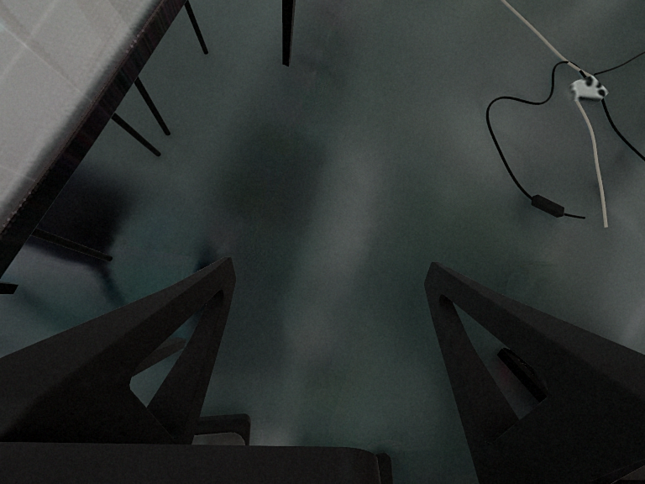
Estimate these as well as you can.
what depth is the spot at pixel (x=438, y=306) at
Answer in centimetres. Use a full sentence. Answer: The z-distance from the camera to the spot at pixel (x=438, y=306) is 10.3 centimetres.
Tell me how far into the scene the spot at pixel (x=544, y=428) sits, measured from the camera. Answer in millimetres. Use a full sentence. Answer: The distance from the camera to the spot at pixel (x=544, y=428) is 57 millimetres.
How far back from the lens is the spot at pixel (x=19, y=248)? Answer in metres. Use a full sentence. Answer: Looking through the camera, the spot at pixel (x=19, y=248) is about 0.103 metres away.
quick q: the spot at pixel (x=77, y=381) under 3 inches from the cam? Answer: yes
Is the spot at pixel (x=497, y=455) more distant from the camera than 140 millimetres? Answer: no
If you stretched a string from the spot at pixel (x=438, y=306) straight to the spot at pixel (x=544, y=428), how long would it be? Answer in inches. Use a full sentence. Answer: As the crow flies, the spot at pixel (x=438, y=306) to the spot at pixel (x=544, y=428) is 1.9 inches.
